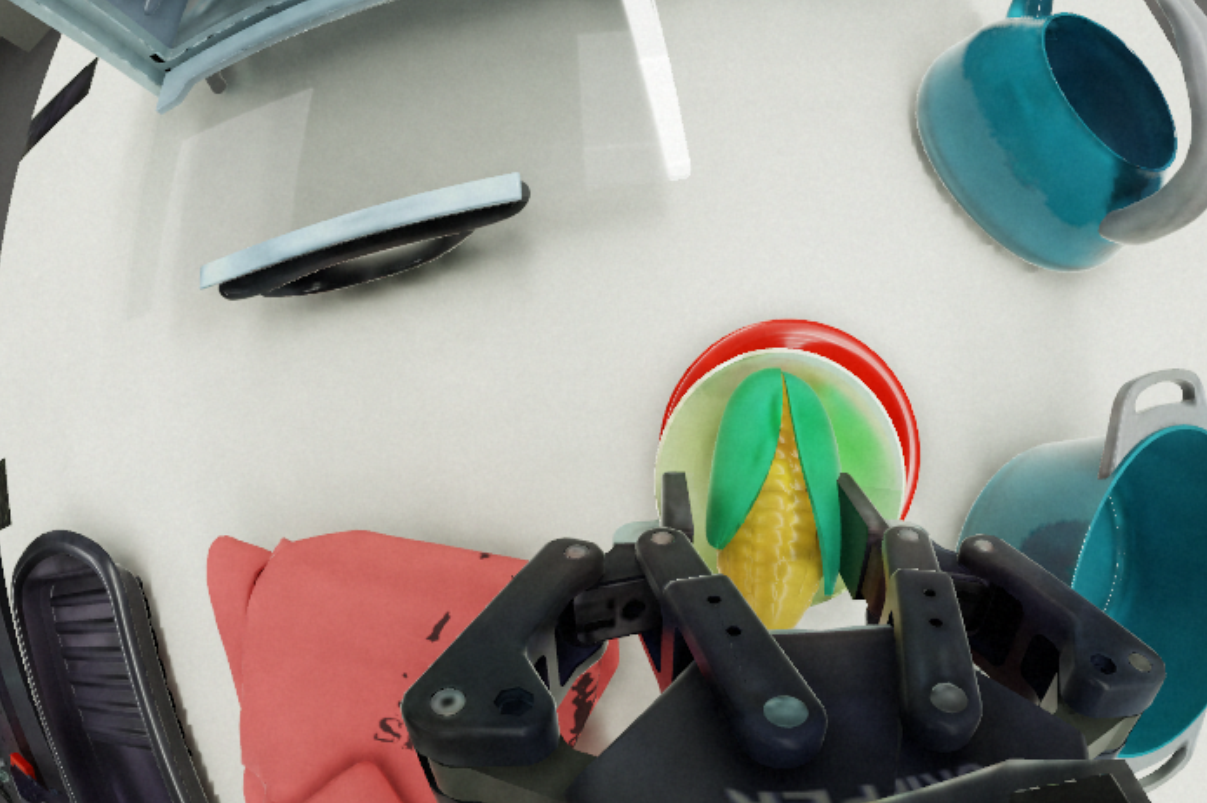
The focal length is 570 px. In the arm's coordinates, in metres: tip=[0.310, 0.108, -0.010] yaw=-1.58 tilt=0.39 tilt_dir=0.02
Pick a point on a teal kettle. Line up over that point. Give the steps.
Teal kettle: at (1053, 181)
Spot straight below the gripper: (745, 495)
Error right in the picture ~ 0.122 m
Error up in the picture ~ 0.118 m
Picture right, in the arm's axes = (cos(yaw), sin(yaw)) = (cos(-1.58), sin(-1.58)) = (-0.009, -1.000)
Picture up, in the arm's axes = (-sin(yaw), cos(yaw)) = (1.000, -0.009)
Move = error right * picture right + error up * picture up = 0.122 * (-0.009, -1.000) + 0.118 * (1.000, -0.009) = (0.117, -0.123) m
Goal = tip + move = (0.310, 0.108) + (0.117, -0.123) = (0.427, -0.015) m
Length of the move = sqrt(0.117**2 + (-0.123)**2) = 0.170 m
Already lined up (within 0.02 m)? 0.170 >= 0.02, so no
